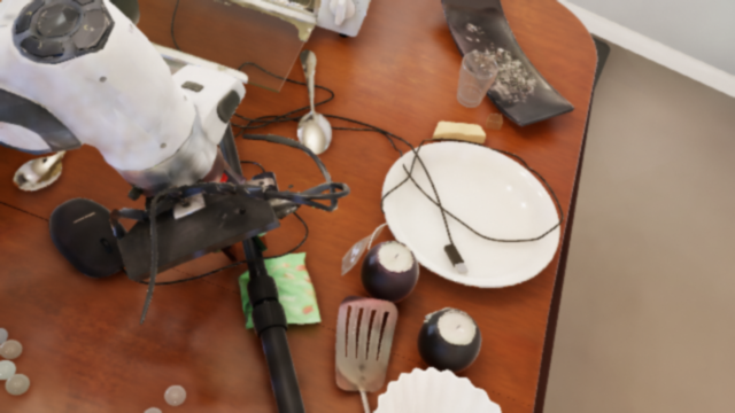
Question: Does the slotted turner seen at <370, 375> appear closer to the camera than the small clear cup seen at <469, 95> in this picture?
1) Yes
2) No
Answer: 1)

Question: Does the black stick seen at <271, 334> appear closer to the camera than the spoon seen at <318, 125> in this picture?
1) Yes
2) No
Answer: 1)

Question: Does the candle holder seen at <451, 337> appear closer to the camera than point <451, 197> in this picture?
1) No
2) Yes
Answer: 2)

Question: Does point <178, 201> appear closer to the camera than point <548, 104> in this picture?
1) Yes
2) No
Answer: 1)

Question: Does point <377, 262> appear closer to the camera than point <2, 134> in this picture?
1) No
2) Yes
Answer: 1)

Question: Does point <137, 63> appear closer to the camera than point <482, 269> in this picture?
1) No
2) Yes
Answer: 2)

